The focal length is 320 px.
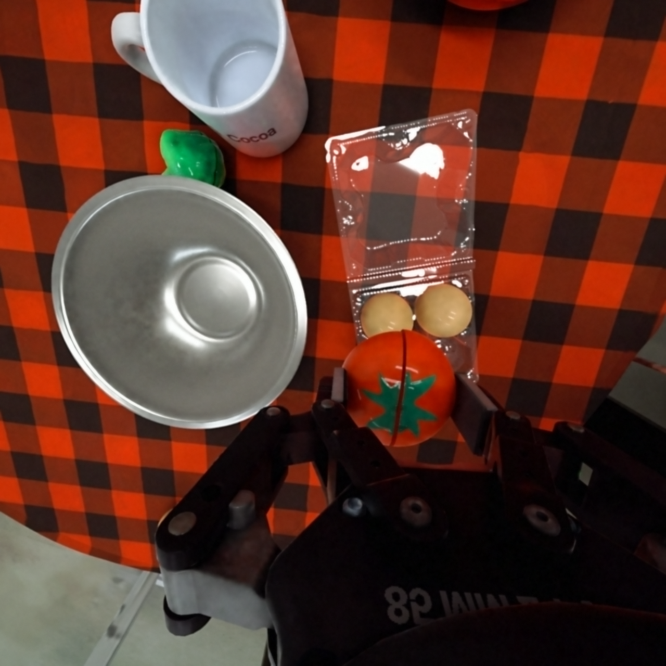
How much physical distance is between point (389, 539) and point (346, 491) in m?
0.018

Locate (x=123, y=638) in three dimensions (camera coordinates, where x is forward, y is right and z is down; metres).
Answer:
(1.171, -0.775, 1.127)

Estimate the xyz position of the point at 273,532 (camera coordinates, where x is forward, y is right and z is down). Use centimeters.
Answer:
(39.9, -7.5, 25.1)

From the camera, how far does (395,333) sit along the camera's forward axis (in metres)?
0.154

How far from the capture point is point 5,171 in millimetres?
293

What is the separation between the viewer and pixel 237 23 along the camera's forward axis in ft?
0.736

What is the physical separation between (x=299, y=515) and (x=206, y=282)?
0.297 meters

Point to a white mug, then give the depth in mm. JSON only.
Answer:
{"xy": [222, 50], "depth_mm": 245}

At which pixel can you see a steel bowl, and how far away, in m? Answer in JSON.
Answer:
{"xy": [156, 256], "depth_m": 0.293}

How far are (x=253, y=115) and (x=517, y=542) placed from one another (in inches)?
9.30

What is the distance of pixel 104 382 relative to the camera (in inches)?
10.42

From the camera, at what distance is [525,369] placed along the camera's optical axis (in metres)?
0.321

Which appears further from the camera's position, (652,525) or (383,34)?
(383,34)

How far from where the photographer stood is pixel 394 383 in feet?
0.465

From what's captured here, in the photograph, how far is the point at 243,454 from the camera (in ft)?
0.302

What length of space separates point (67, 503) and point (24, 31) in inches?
19.44

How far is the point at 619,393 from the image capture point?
109.6cm

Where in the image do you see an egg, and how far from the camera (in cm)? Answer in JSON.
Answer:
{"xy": [438, 300], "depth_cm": 24.9}

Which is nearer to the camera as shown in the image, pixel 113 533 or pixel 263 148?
pixel 263 148
